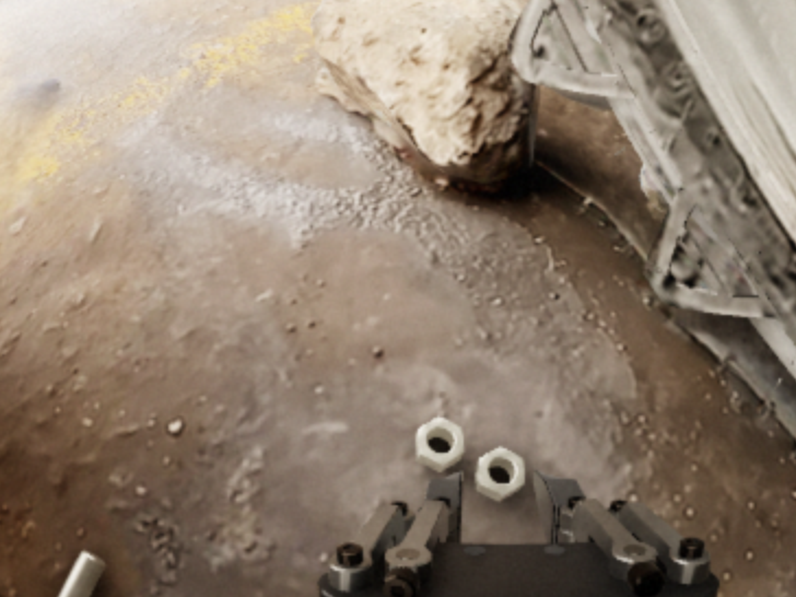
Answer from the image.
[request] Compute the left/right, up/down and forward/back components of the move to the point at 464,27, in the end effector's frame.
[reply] Left: 1.5 cm, up: 23.6 cm, forward: 8.4 cm.
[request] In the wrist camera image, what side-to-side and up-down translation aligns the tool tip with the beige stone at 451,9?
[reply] Left: 2.3 cm, up: 25.1 cm.
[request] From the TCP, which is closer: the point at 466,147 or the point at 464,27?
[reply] The point at 466,147.
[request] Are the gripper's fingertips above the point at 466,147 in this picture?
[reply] No.
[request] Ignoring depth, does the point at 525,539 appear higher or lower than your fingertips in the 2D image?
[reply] Lower.
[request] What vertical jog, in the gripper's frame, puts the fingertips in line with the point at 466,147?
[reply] Up: 16.0 cm.
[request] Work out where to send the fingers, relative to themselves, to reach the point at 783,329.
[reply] Right: 13.9 cm, up: 6.0 cm, forward: 1.3 cm.
